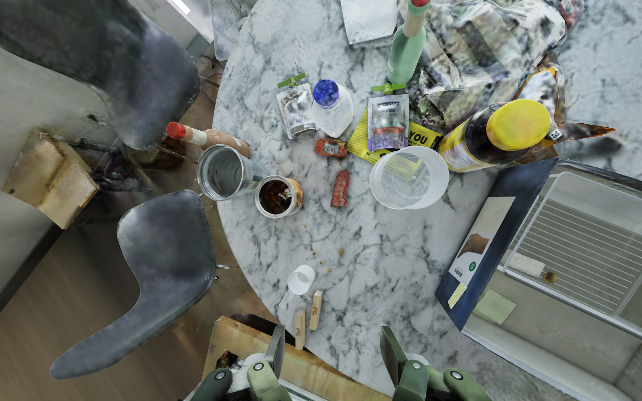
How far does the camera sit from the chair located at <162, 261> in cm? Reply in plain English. It's roughly 93.2 cm from the lens.
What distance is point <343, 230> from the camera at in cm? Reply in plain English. 44.4 cm from the camera.
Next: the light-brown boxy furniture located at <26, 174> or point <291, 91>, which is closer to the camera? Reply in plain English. point <291, 91>
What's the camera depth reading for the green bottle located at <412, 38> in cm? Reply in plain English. Around 30.1 cm.
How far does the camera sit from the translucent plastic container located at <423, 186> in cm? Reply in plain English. 28.1 cm, roughly.
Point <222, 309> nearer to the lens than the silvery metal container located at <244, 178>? no
